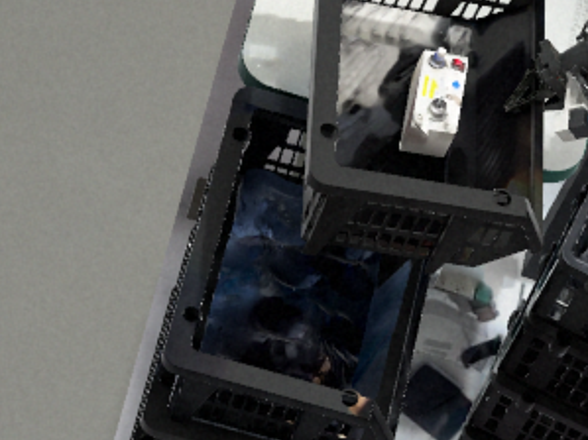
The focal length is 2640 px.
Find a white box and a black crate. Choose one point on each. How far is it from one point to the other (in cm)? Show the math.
White box: at (435, 95), depth ≈ 364.1 cm
Black crate: at (463, 220), depth ≈ 348.8 cm
Offset in the image plane ≈ 18.5 cm
Depth offset = 364.1 - 348.8 = 15.3 cm
Distance = √(offset in the image plane² + depth offset²) = √(18.5² + 15.3²) = 24.0 cm
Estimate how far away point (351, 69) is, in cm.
370.0
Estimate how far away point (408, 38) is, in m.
3.75
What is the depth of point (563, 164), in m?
3.86
